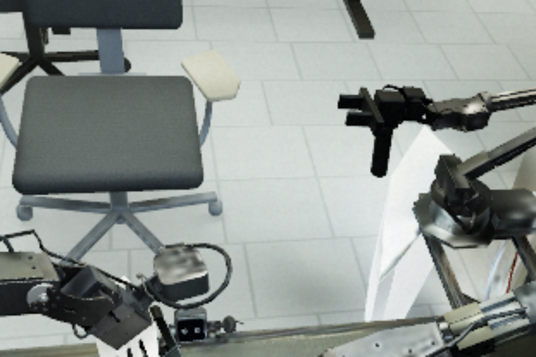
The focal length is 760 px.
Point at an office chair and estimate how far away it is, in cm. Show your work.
Location: (135, 118)
Opposite edges: (14, 167), (222, 58)
Size in the image = √((222 − 14)² + (167 − 58)²) = 235 px
Physical size ≈ 57.3 cm
Distance from the camera = focal length × physical size / size in the image = 760 × 57.3 / 235 = 185.3 cm
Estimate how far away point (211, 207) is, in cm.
241.1
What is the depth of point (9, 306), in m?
0.656
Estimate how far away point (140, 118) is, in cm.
204.2
